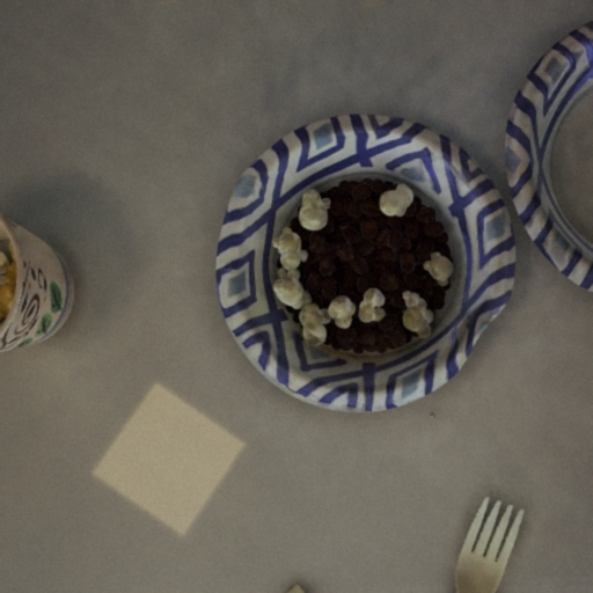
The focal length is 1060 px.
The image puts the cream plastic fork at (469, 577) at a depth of 0.548 m.
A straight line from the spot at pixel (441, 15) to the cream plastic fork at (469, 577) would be 0.299 m long.
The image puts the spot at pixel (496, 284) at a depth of 0.525 m.
